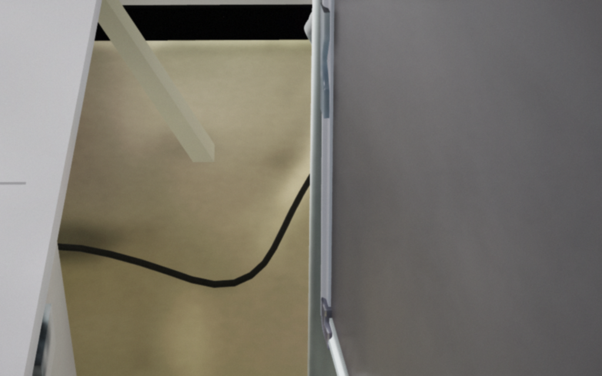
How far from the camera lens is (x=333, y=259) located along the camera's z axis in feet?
3.65

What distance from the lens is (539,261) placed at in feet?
1.89

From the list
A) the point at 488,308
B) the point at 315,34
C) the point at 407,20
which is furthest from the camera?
the point at 315,34

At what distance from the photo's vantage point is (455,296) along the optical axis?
0.73m

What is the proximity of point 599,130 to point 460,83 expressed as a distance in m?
0.18

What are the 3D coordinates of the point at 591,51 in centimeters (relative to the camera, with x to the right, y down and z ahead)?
(9.9, -4.7, 49.3)

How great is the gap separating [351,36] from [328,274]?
256 millimetres

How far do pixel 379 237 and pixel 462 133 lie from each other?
0.798 ft

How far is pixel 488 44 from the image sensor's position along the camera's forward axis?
61.9 centimetres

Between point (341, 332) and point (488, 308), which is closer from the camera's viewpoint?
point (488, 308)

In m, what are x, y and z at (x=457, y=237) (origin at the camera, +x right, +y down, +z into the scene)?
(0.077, 0.024, 0.710)

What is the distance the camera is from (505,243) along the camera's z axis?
62.3cm

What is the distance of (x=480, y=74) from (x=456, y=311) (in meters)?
0.14

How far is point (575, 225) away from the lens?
0.53 m

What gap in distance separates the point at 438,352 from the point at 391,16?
0.19m

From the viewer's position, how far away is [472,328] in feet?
2.29

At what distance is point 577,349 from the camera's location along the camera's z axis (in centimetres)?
54.1

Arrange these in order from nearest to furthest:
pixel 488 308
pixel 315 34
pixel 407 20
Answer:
pixel 488 308 → pixel 407 20 → pixel 315 34

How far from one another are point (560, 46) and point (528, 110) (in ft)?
0.17

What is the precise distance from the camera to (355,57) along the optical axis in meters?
0.93

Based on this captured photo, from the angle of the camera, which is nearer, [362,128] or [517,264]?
[517,264]

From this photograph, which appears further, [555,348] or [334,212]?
[334,212]

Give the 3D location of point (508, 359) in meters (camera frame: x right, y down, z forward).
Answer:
(0.092, 0.076, 0.638)
